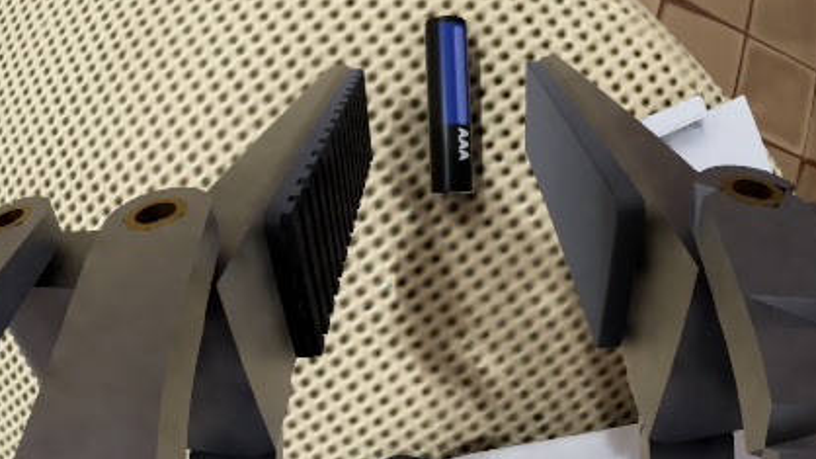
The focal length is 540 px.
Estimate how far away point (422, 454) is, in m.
0.137
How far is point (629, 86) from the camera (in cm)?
13.7
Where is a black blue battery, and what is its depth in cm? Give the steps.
Location: (446, 38)
Edges: (445, 15), (452, 197)
Apparent span = √((452 − 445)² + (197 − 15)²) = 182 px
Actual span ≈ 4.4 cm
Distance from the camera = focal length × actual span / apparent span = 540 × 4.4 / 182 = 13.1 cm
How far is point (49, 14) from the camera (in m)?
0.140
